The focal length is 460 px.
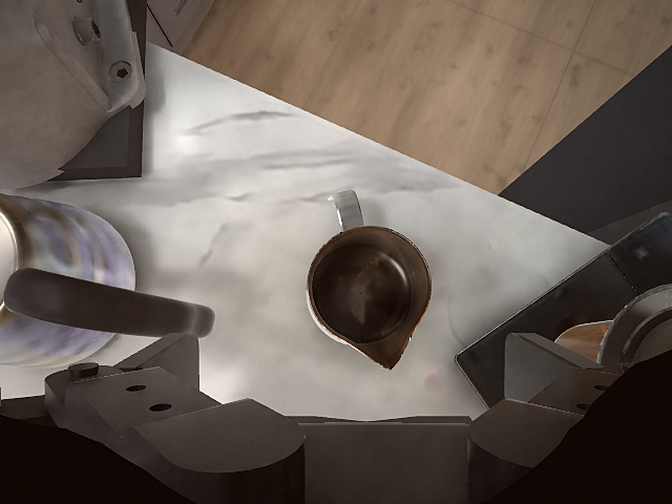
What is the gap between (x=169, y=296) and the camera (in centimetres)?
33.5

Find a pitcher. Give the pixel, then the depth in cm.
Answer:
(361, 285), 33.1 cm

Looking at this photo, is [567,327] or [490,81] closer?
[567,327]

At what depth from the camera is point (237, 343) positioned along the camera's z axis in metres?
0.33

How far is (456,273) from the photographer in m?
0.34

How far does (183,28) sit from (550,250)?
120.5 cm

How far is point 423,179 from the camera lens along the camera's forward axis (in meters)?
0.35

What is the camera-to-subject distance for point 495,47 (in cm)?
127.6

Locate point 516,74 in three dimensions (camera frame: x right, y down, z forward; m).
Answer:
(0.492, -0.486, 1.262)

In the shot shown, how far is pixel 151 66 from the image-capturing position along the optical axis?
366mm

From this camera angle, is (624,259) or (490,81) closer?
(624,259)

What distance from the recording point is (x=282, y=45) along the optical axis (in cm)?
128.1

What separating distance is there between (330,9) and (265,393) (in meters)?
1.25

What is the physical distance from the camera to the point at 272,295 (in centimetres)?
33.5

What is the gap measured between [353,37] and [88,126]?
1.11 m

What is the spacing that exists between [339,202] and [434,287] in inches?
4.16

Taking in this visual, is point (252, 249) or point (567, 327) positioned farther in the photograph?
point (252, 249)

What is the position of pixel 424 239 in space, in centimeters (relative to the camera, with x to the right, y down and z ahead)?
(6.5, -0.9, 34.1)
